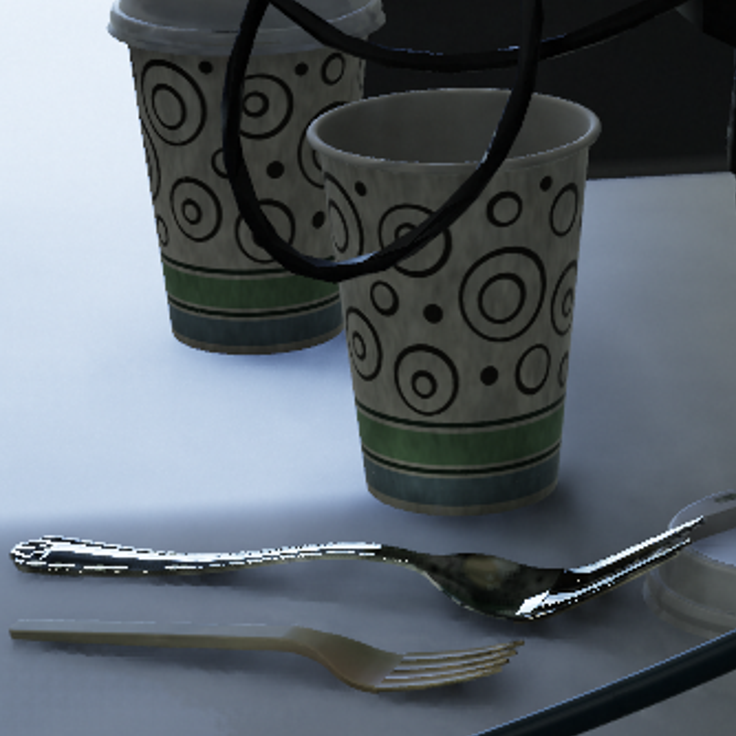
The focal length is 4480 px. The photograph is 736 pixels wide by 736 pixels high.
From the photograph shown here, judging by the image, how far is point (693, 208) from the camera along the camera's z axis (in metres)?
1.66

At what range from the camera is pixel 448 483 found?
134.9 centimetres

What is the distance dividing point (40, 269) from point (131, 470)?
218 mm

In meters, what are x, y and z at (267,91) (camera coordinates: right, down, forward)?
(-0.033, -0.091, 1.467)

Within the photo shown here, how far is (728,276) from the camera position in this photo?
1574mm

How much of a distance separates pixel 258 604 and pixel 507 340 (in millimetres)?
112

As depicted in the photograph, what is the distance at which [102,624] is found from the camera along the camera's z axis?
49.82 inches

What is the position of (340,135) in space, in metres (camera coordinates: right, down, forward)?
(-0.008, -0.071, 1.363)

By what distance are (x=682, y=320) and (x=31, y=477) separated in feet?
0.83

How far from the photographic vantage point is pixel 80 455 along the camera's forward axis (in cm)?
141.8

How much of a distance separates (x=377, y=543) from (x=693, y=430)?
13.6 cm

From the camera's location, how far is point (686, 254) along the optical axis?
63.01 inches

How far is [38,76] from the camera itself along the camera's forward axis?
6.116ft

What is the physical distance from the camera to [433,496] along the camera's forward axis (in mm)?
1352
